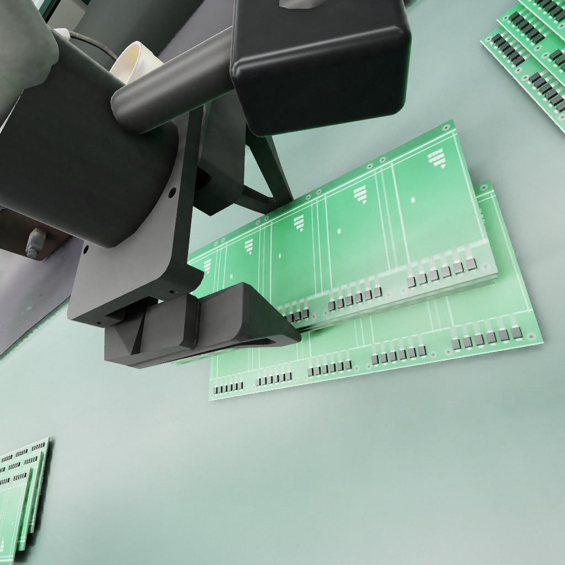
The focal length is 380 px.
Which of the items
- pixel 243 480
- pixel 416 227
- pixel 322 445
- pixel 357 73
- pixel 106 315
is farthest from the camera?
pixel 243 480

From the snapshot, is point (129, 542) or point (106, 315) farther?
point (129, 542)

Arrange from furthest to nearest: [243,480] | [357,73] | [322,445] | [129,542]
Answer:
1. [129,542]
2. [243,480]
3. [322,445]
4. [357,73]

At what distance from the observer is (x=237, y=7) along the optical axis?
0.319ft

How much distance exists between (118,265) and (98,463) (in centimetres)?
26.4

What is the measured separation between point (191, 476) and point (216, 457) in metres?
0.03

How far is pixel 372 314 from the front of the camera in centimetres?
17.4

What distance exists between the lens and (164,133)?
5.19 inches

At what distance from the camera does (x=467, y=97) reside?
0.21 meters

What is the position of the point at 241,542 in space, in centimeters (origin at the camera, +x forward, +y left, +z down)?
(20.8, 2.2, 14.1)

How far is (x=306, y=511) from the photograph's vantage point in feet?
0.62

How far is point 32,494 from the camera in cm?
35.6

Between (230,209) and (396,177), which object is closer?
(396,177)

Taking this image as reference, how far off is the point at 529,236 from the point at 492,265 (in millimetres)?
41

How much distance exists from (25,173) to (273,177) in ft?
0.41

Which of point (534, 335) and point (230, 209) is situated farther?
point (230, 209)

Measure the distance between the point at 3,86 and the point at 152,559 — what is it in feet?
0.90

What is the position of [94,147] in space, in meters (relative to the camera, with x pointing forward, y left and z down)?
(0.113, 0.056, -0.040)

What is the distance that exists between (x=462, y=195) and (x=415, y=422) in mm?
101

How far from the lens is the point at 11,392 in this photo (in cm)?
50.3

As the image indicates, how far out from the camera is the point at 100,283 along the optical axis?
138 millimetres

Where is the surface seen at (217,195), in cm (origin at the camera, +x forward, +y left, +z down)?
(14.6, 2.5, -3.3)

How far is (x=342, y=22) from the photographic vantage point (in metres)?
0.09
